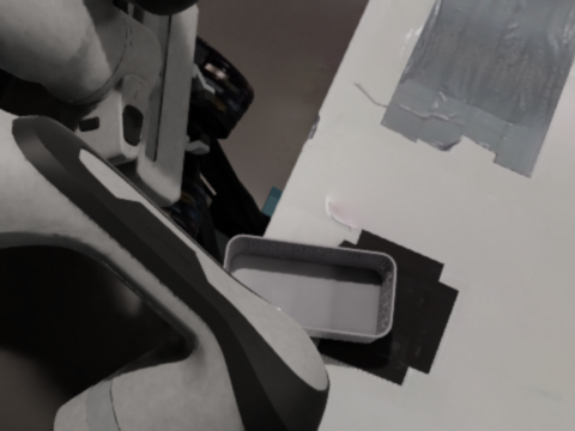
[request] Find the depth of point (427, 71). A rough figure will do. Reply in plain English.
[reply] Looks like 118 cm.
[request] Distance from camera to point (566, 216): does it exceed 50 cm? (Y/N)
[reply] Y
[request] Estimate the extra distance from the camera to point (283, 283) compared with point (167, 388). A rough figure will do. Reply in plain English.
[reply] About 47 cm.
